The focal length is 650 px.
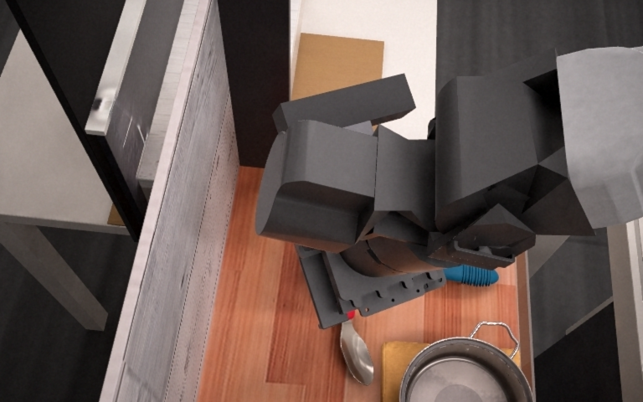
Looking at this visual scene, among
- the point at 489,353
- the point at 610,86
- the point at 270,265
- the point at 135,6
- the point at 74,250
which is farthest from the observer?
the point at 74,250

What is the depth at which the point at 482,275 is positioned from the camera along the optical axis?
56.1cm

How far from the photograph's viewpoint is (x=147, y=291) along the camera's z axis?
0.33m

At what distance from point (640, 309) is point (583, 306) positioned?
84.2 cm

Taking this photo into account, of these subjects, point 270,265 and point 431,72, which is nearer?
point 270,265

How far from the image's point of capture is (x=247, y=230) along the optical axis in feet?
1.93

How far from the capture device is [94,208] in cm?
80.1

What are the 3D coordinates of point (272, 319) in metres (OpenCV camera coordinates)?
(-0.042, 0.101, 0.551)

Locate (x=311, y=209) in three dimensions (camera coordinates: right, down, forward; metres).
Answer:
(-0.005, 0.004, 0.323)

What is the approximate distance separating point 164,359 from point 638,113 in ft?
0.94

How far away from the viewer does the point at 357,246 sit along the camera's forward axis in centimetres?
40.0

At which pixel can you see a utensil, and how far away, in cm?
(364, 374), 52.6 cm

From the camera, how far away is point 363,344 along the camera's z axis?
1.778ft

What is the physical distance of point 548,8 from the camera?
5.742 ft

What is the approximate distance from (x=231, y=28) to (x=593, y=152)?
0.28 metres

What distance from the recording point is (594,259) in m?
1.41

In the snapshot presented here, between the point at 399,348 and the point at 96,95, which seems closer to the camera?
the point at 399,348

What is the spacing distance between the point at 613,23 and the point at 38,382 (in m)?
1.64
